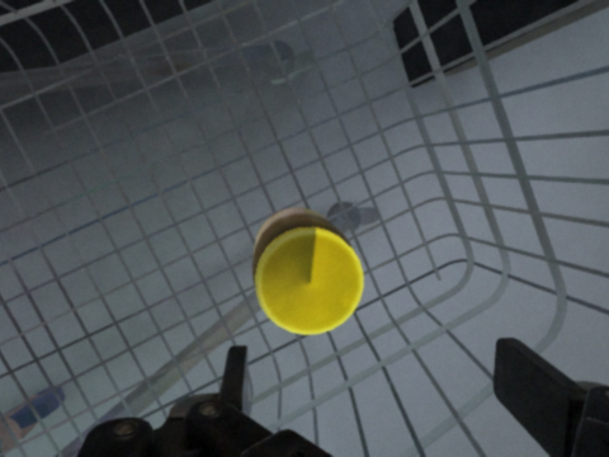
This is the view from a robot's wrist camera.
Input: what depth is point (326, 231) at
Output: about 0.256m
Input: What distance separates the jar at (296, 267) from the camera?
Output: about 0.256m
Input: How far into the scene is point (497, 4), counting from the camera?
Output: about 0.496m
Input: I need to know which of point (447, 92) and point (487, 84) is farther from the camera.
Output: point (447, 92)
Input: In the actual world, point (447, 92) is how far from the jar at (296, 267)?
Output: about 0.151m
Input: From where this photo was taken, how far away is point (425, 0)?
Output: about 0.623m
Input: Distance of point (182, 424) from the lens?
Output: about 0.107m
